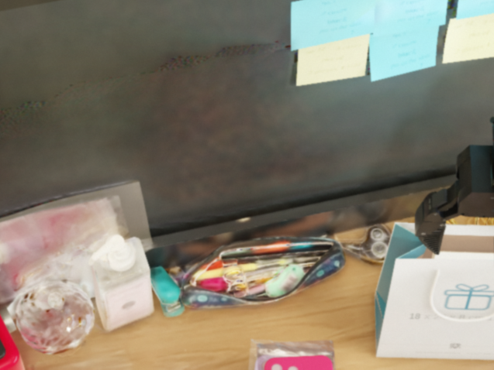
[request] Any idea how far the pump bottle @ 119,296 is from the cut glass jar @ 67,324?
[reply] ~0.07 m
[request] If I'm looking through this camera, how far away is the navy pencil case @ 336,255?
[reply] ~1.92 m
[request] Measure the width of the cut glass jar from the image.
[reply] ~0.09 m
